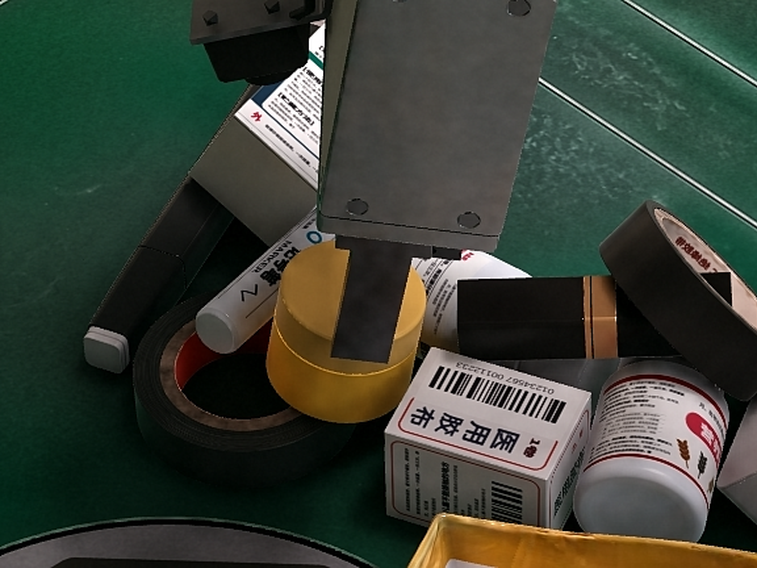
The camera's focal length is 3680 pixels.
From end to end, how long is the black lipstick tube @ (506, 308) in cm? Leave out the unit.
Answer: 4.3
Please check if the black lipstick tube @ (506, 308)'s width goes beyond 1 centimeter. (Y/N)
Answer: Y
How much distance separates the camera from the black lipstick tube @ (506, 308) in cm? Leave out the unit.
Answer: 99.6
